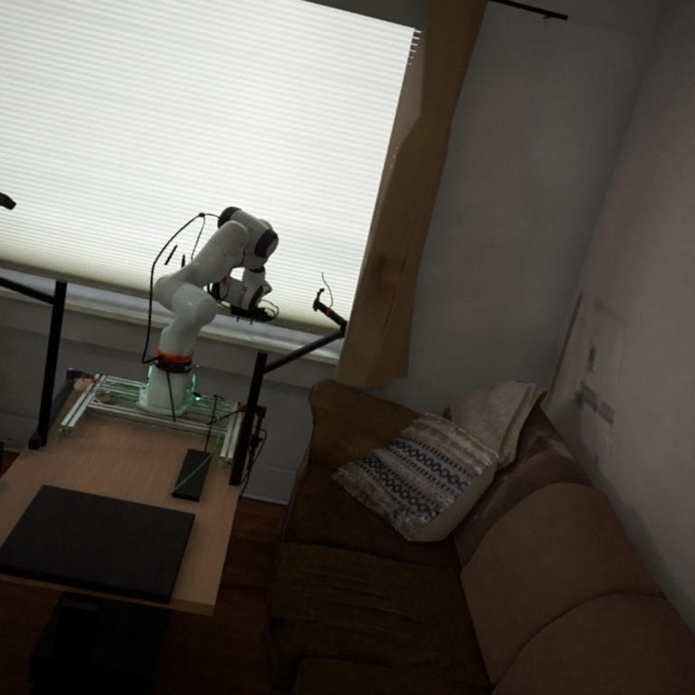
depth at the black rectangular slab at (x=132, y=539)	6.7 feet.
range to the curtain at (x=442, y=81)	10.1 feet.
the patterned pillow at (x=422, y=502) distance to camera	9.4 feet.
camera range to the surface at (x=433, y=532)	9.4 feet.
the surface at (x=591, y=263) camera range	11.2 feet.
the surface at (x=572, y=232) observed depth	11.4 feet.
the surface at (x=101, y=17) camera depth	10.0 feet.
the patterned pillow at (x=422, y=502) to the black rectangular slab at (x=132, y=539) straight line	3.8 feet.
